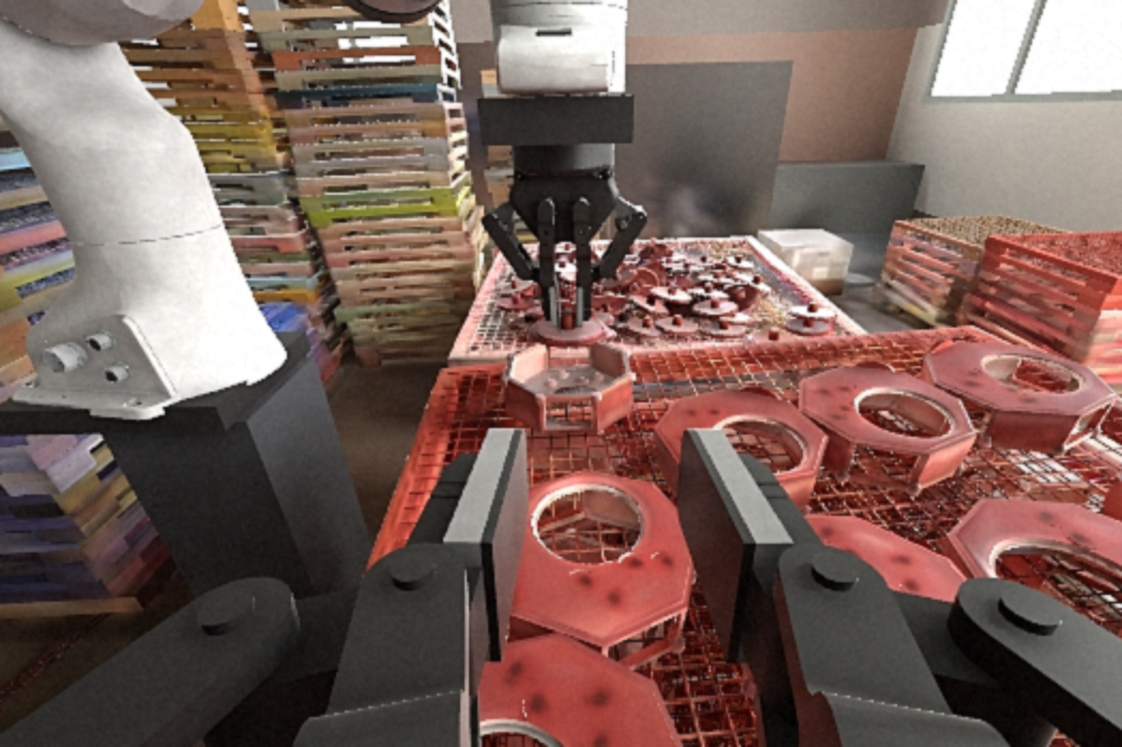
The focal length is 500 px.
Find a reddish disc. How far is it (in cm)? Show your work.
Position in the image: (568, 337)
Opposite edges: (529, 329), (607, 329)
Size in pixels = 607 - 529 = 78 px
Actual size ≈ 6.8 cm
Depth = focal length · actual size / size in pixels = 500 · 6.8 / 78 = 43.6 cm
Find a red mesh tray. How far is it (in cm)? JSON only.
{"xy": [784, 356], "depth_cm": 53.9}
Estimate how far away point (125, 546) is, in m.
1.096
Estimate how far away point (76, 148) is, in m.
0.368
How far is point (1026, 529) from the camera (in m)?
0.274
